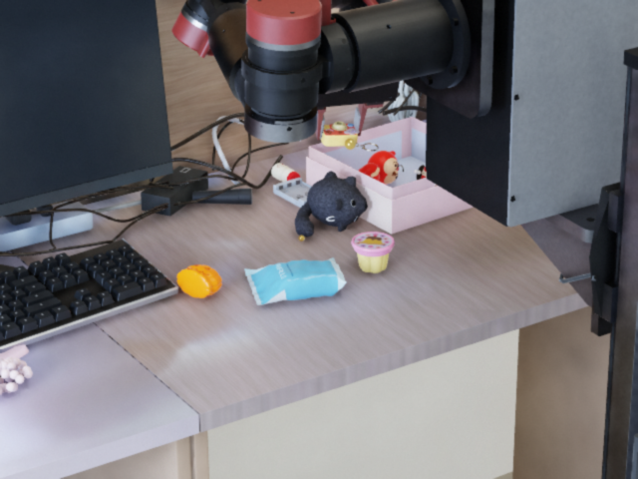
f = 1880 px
Seen from the camera, the small orange toy located at column 196, row 282 lies at a depth of 240 cm.
The camera sees the black keyboard located at column 73, row 296 at a depth of 237 cm.
In the depth comparison of point column 232, row 80 and the black plush cat located at column 327, row 203, the closer one is point column 232, row 80.
Point column 627, row 153 is at a depth of 192 cm.
